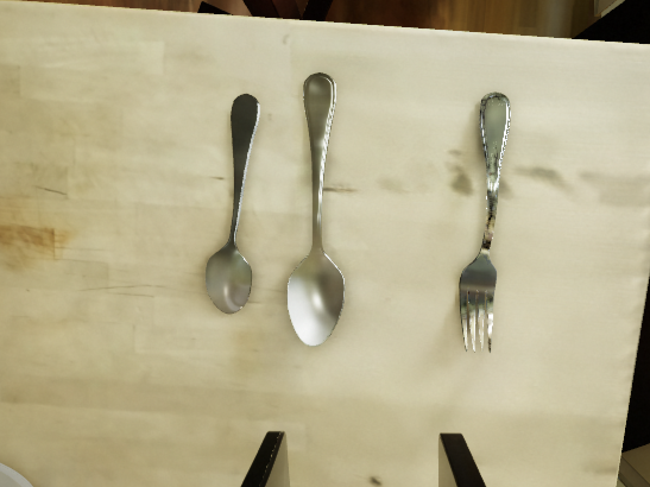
The segment joining the spoon at <225, 276> and the point at <309, 88> has a length of 0.15 meters.
The spoon at <225, 276> has a depth from the camera of 0.25 meters.
The photo places the silver fork at <491, 105> at a depth of 0.22 meters.
Between the point at <253, 7> and the point at <233, 265>, the one that comes first in depth is the point at <233, 265>.
